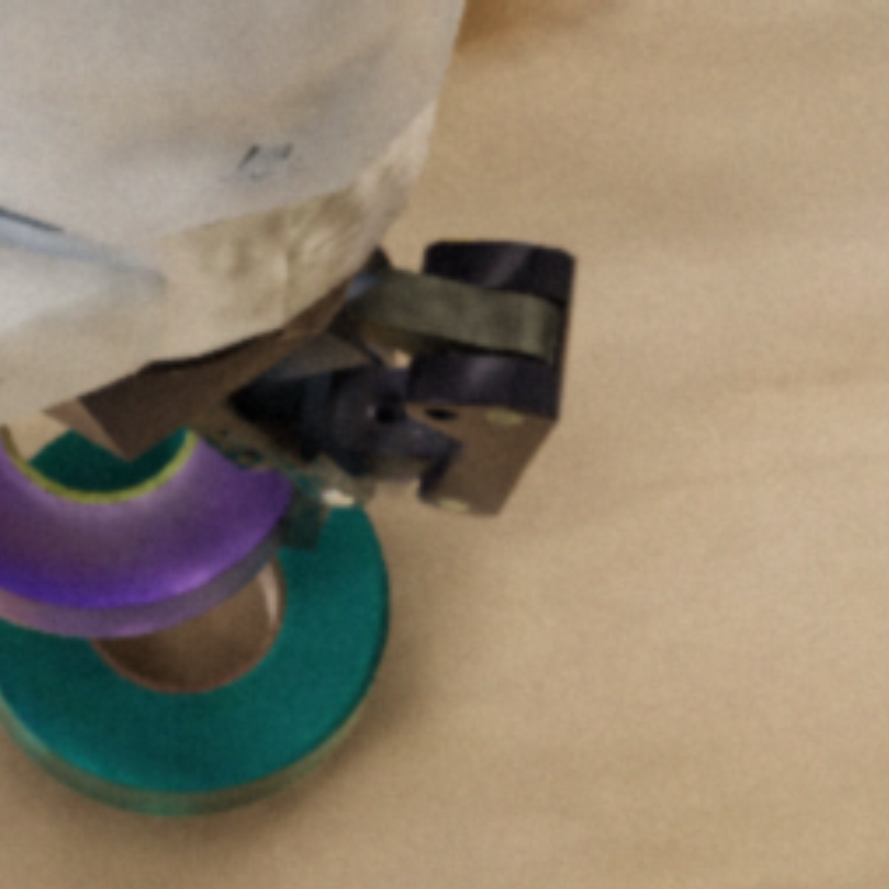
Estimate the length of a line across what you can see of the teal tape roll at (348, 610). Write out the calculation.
Actual span ≈ 6.9 cm
Opposite edges: (7, 732), (387, 632)
Apparent span = √((387 - 7)² + (732 - 632)²) = 393 px
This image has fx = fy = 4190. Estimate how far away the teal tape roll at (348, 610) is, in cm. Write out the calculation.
Distance = focal length × actual span / apparent span = 4190 × 6.9 / 393 = 73.6 cm
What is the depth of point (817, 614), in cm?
79.0
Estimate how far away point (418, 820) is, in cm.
76.7
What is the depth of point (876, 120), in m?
0.81
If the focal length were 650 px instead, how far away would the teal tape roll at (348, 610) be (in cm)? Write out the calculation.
Distance = focal length × actual span / apparent span = 650 × 6.9 / 393 = 11.4 cm
